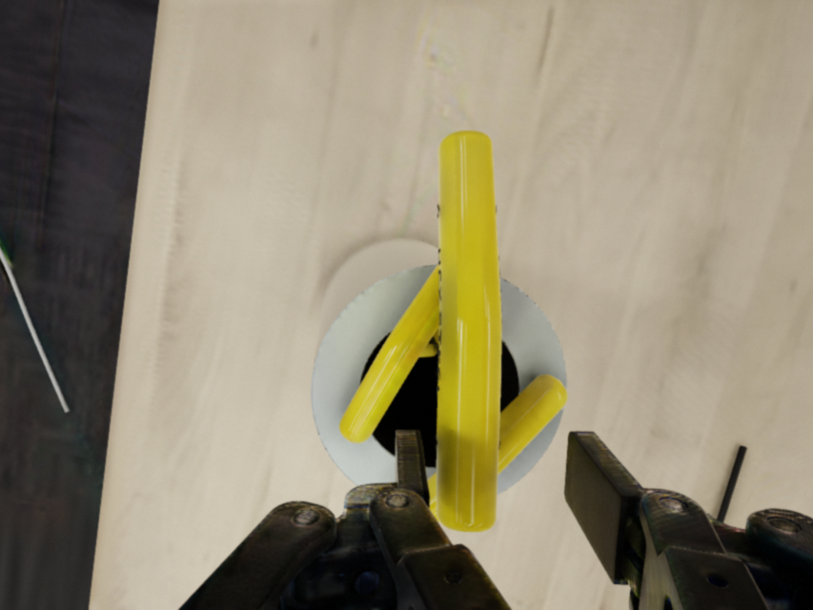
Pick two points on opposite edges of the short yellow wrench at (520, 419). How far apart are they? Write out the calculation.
Physical size ≈ 1.5 cm
Opposite edges: (507, 406), (536, 434)
Size in pixels = √((536 − 507)² + (434 − 406)²) = 40 px
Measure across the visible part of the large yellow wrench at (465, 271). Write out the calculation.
Physical size ≈ 12.2 cm
Opposite edges: (465, 130), (465, 531)
Size in pixels = 531 − 130 = 401 px
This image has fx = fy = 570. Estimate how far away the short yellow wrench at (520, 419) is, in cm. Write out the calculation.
Distance = focal length × physical size / size in pixels = 570 × 1.5 / 40 = 21.4 cm
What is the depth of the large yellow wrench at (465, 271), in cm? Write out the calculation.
Distance = focal length × physical size / size in pixels = 570 × 12.2 / 401 = 17.3 cm
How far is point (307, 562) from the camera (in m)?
0.104
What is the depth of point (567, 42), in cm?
34.7
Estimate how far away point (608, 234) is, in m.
0.369
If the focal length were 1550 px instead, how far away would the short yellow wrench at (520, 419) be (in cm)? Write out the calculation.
Distance = focal length × physical size / size in pixels = 1550 × 1.5 / 40 = 58.1 cm
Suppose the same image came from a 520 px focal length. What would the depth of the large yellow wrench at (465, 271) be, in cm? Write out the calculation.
Distance = focal length × physical size / size in pixels = 520 × 12.2 / 401 = 15.8 cm
